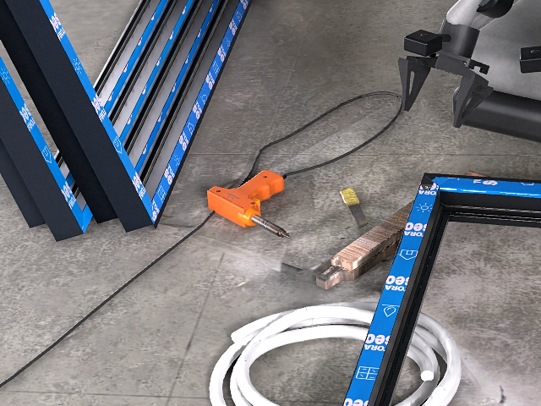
the scraper blade at x=356, y=211 vs the white hose coil at x=242, y=392 farther	scraper blade
the brown wooden batten at x=360, y=258 depth value (centimetres)	256
line length the point at x=260, y=231 to the point at x=486, y=5 (centimetres)	48
